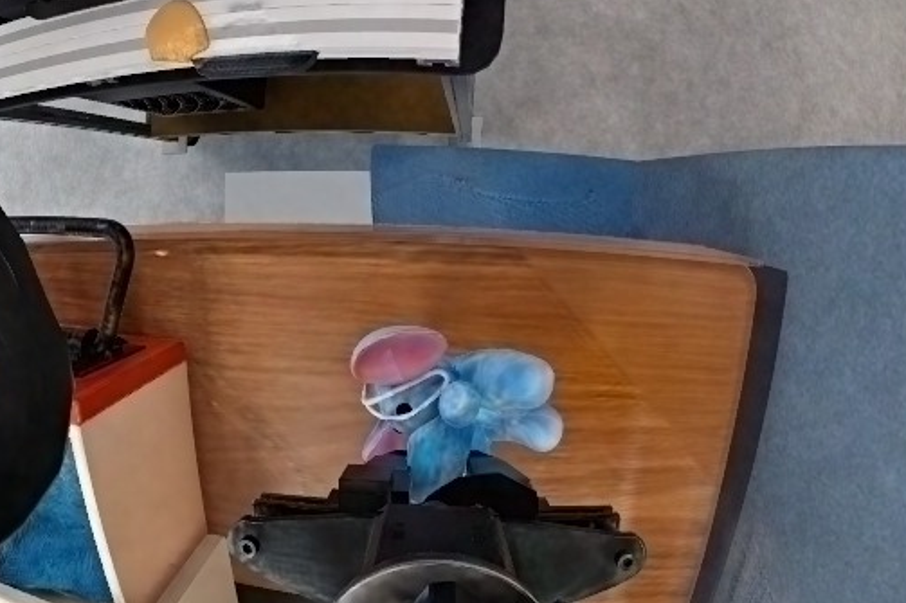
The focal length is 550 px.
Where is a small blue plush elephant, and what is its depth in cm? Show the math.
Pixel: (406, 377)
Edges: (380, 418), (549, 396)
Size in the image = √((549 − 380)² + (418 − 396)²) = 170 px
True size ≈ 5.4 cm
Depth = focal length × true size ÷ size in the image = 550 × 5.4 ÷ 170 = 17.5 cm
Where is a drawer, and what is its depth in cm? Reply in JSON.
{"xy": [157, 519], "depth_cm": 21.0}
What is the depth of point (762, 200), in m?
0.253
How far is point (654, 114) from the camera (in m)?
0.826
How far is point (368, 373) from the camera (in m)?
0.166
